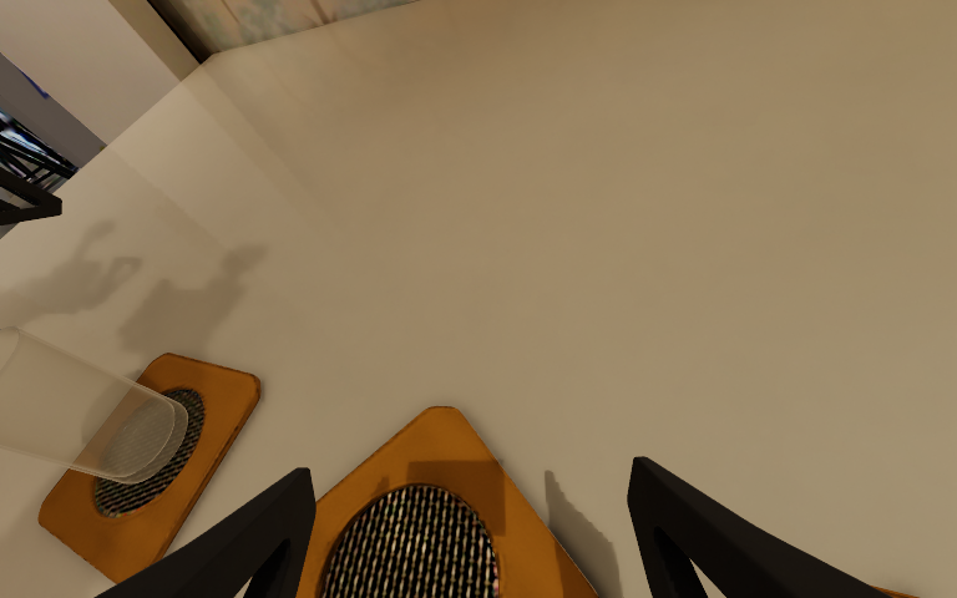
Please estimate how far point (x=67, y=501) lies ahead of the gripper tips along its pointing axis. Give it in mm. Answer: ~173 mm
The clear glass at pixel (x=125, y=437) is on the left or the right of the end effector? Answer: Left
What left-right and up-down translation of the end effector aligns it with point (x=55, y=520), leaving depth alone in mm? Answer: 302 mm to the left; 187 mm down
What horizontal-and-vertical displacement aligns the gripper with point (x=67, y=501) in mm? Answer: 299 mm to the left; 180 mm down
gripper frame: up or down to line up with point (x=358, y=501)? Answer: Down
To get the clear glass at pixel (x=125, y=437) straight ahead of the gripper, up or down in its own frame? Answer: Down
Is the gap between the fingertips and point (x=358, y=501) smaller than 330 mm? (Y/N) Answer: Y
